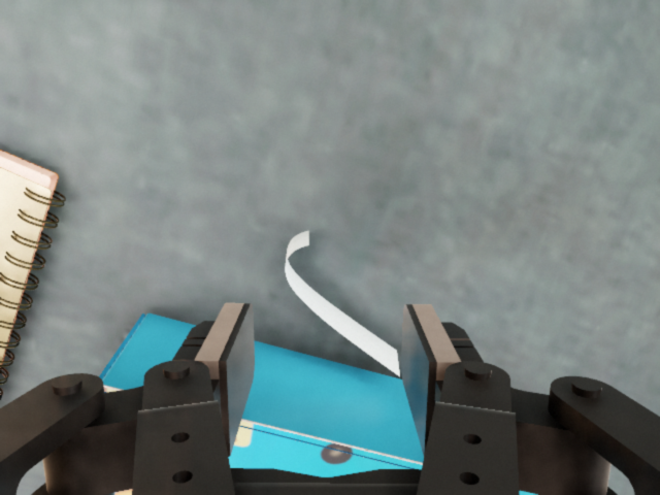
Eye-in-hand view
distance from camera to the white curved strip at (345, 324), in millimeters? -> 224mm.
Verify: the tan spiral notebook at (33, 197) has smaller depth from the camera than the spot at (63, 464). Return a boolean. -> False
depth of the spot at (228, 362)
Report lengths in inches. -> 4.8in.
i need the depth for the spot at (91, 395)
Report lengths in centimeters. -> 10.4cm.
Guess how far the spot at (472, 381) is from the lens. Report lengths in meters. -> 0.110m.
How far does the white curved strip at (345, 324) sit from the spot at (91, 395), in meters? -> 0.129m.
